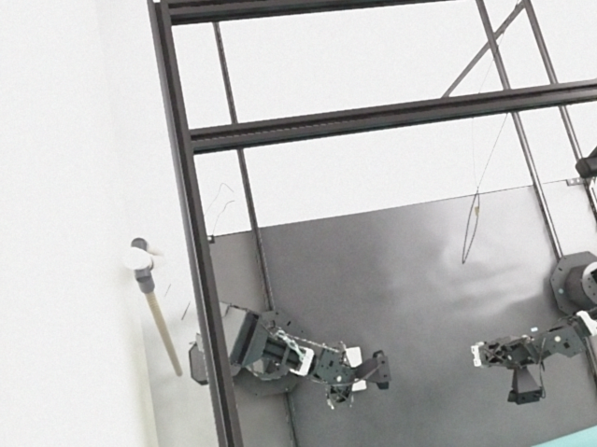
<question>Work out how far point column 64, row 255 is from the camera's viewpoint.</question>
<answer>1.06 m</answer>
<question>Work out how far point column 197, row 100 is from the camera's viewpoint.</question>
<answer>2.42 m</answer>
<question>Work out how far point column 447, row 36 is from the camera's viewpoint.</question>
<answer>2.69 m</answer>
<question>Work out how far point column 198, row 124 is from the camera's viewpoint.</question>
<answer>2.40 m</answer>
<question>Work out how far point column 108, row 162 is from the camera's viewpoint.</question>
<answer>1.98 m</answer>
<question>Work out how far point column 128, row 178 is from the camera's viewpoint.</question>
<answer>2.29 m</answer>
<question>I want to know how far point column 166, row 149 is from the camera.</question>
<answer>2.35 m</answer>
